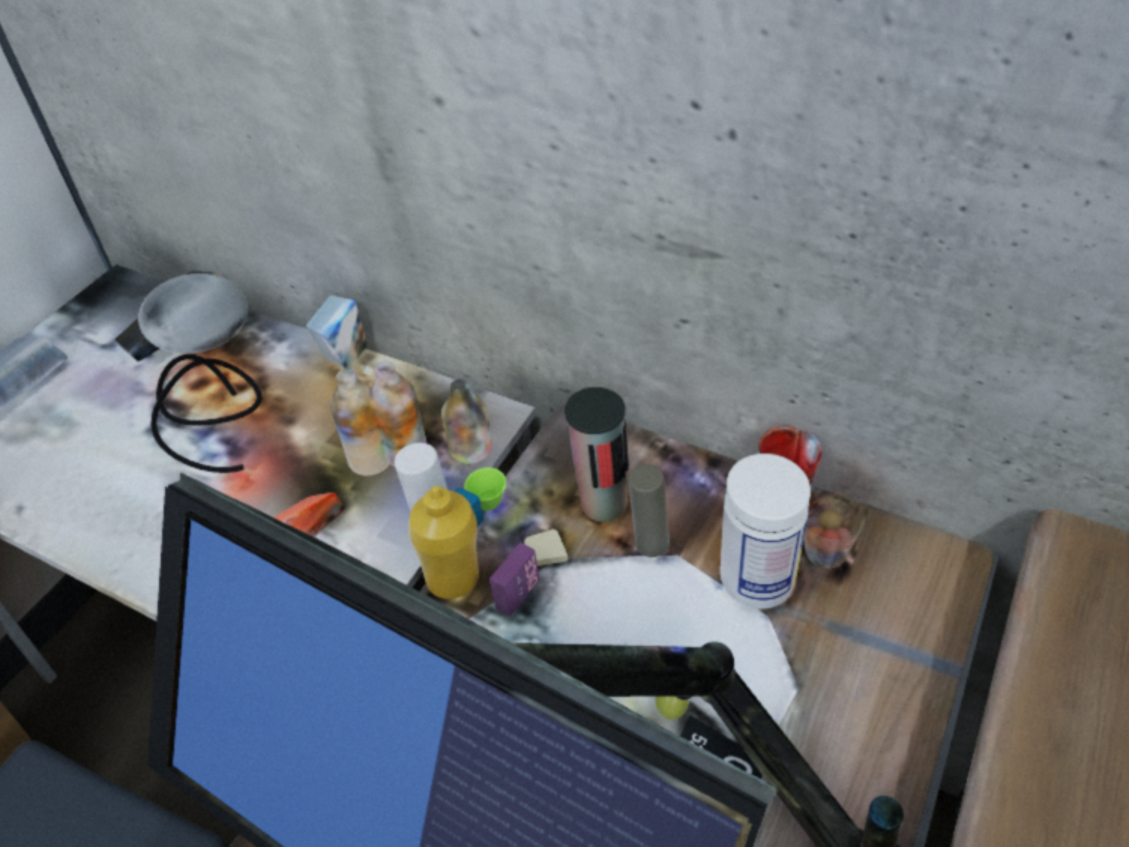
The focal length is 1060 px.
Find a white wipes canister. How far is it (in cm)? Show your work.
Location: (778, 497)
Edge pixels: (722, 527), (804, 534)
Span in pixels = √((804 − 722)² + (534 − 527)²) = 82 px
Real span ≈ 10.8 cm
Depth = focal length × real span / span in pixels = 1060 × 10.8 / 82 = 139.6 cm
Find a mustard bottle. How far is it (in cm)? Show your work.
Location: (437, 523)
Edge pixels: (411, 543), (475, 541)
Span in pixels = √((475 − 411)² + (543 − 541)²) = 64 px
Real span ≈ 8.4 cm
Depth = focal length × real span / span in pixels = 1060 × 8.4 / 64 = 139.1 cm
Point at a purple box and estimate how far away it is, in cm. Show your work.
Location: (509, 587)
Edge pixels: (495, 603), (535, 552)
Span in pixels = √((535 − 495)² + (603 − 552)²) = 65 px
Real span ≈ 8.8 cm
Depth = focal length × real span / span in pixels = 1060 × 8.8 / 65 = 143.5 cm
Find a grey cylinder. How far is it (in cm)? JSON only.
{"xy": [650, 499], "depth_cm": 144.4}
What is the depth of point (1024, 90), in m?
1.094
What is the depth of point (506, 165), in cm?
148.0
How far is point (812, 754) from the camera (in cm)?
132.4
